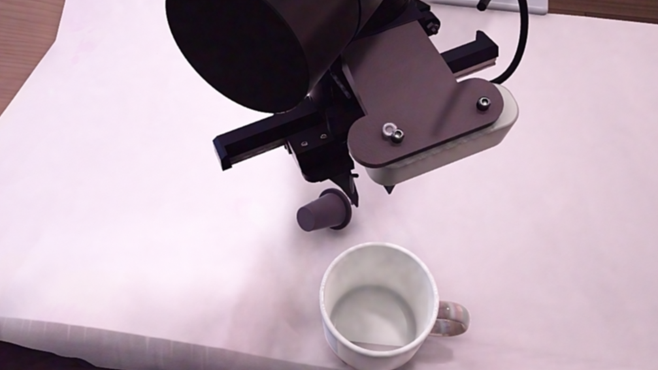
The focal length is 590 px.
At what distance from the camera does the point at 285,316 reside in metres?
0.478

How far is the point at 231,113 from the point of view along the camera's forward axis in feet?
1.918

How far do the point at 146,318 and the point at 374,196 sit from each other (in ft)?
0.729

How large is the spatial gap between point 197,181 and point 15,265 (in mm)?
169

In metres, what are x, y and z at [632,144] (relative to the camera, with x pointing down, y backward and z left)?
(-0.039, -0.558, -0.289)

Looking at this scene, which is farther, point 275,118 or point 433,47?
point 275,118

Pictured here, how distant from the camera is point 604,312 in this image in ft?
1.583

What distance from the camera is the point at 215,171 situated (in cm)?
55.4

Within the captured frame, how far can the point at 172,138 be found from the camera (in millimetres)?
571

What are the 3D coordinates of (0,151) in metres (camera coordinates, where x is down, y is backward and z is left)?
(-0.032, -0.568, 0.318)

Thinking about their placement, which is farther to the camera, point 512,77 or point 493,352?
point 512,77

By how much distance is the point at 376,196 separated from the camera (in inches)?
21.17

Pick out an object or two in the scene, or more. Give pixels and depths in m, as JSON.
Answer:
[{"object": "coffee cup", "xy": [365, 310], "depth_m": 0.483}, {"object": "coffee capsule", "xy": [332, 214], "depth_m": 0.492}]

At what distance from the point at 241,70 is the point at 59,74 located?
0.471 metres

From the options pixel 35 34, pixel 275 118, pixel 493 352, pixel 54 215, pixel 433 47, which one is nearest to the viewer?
pixel 433 47

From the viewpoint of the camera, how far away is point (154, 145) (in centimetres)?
56.8

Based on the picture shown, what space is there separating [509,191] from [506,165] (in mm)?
28

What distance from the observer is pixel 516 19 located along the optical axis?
63.6cm
